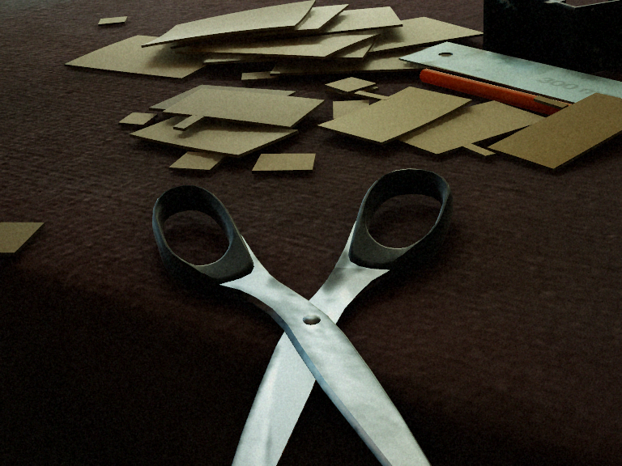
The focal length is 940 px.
the steel scissors at (333, 363) camera range: 0.25 metres
the spot at (193, 283) camera range: 0.30 metres
the spot at (372, 384) camera range: 0.24 metres
the orange pencil at (435, 77) camera range: 0.47 metres
